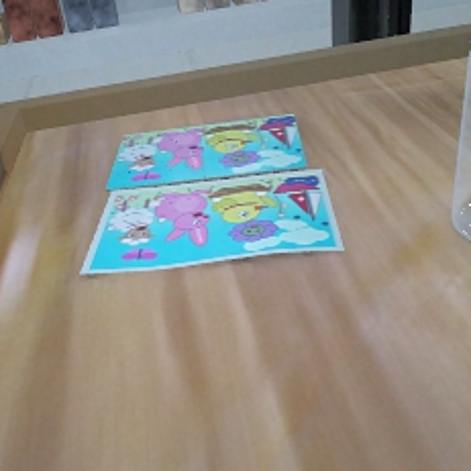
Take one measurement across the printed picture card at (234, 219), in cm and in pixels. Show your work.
True span: about 15.7 cm
Opposite edges: (94, 234), (331, 209)
Span in the image = sqrt((331 - 94)^2 + (234 - 209)^2) = 238 px
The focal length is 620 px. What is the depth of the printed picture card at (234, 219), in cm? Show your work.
Depth = focal length * true span / span in the image = 620 * 15.7 / 238 = 40.9 cm
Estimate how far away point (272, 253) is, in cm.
37.0
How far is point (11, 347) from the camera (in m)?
0.330
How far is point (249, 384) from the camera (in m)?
0.285
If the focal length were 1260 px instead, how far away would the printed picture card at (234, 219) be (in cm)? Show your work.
Depth = focal length * true span / span in the image = 1260 * 15.7 / 238 = 83.1 cm
